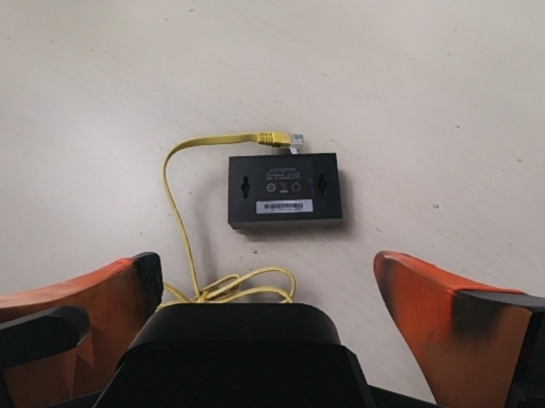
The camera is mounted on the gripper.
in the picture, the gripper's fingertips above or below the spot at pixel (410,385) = above
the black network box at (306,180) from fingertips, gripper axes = right by 23mm, up by 25mm, forward by 88mm
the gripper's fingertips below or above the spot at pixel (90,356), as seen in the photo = above
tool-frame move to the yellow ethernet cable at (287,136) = right by 9mm, up by 57mm, forward by 118mm
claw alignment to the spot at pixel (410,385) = right by 92mm, down by 105mm
